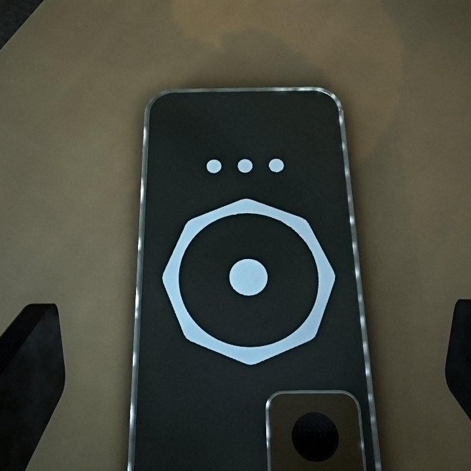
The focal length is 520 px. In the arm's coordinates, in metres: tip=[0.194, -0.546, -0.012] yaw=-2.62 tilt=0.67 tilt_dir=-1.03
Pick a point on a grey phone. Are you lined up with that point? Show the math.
Grey phone: at (273, 203)
Spot straight below the gripper: (245, 339)
Offset right in the image ≈ 0.009 m
Offset up in the image ≈ 0.046 m
Image right, in the arm's axes = (cos(yaw), sin(yaw)) = (cos(-2.62), sin(-2.62)) = (-0.867, -0.498)
Image up, in the arm's axes = (-sin(yaw), cos(yaw)) = (0.498, -0.867)
Move = offset right × image right + offset up × image up = 0.009 × (-0.867, -0.498) + 0.046 × (0.498, -0.867) = (0.015, -0.044) m
Goal = tip + move = (0.194, -0.546) + (0.015, -0.044) = (0.209, -0.590) m
Length of the move = √(0.015² + (-0.044)²) = 0.046 m
Lined up (within 0.02 m)? 0.046 ≥ 0.02, so no
